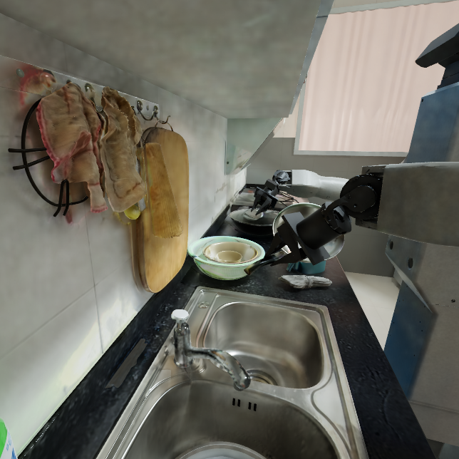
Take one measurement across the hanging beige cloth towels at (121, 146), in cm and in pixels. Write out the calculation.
Physical span ≈ 18.4 cm
Endpoints: (117, 92), (126, 209)
Apparent span = √((126 - 117)² + (209 - 92)²) = 117 px
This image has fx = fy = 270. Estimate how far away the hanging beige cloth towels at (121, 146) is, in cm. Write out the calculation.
Depth = focal length × physical span / apparent span = 270 × 18.4 / 117 = 42.5 cm
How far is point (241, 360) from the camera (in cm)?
82.2
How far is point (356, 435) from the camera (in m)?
0.442
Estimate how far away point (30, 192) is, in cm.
33.5
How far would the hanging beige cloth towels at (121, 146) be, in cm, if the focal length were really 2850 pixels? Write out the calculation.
Depth = focal length × physical span / apparent span = 2850 × 18.4 / 117 = 448.2 cm
